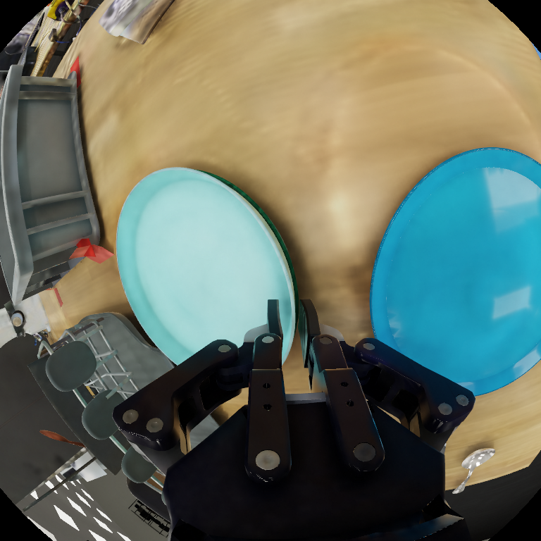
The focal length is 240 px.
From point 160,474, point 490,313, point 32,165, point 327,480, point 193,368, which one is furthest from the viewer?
point 160,474

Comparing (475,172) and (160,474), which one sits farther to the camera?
(160,474)

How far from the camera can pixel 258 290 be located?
0.538 feet

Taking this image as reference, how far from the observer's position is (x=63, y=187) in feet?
0.655

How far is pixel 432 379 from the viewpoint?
71mm

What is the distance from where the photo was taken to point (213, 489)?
0.136 ft

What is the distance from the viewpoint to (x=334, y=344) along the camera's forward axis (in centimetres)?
9.8

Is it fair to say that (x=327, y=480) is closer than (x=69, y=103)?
Yes

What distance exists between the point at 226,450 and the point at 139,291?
0.215 metres

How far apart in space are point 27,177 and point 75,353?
0.668 ft

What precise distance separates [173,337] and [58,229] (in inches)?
7.28

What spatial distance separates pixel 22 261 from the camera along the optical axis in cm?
14.3

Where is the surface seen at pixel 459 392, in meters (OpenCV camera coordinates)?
(0.070, 0.046, 0.061)

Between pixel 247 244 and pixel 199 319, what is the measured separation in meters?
0.092

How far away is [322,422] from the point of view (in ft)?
0.208

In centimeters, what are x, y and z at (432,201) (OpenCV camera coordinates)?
(9.2, -3.9, 11.0)

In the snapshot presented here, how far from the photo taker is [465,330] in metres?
0.121
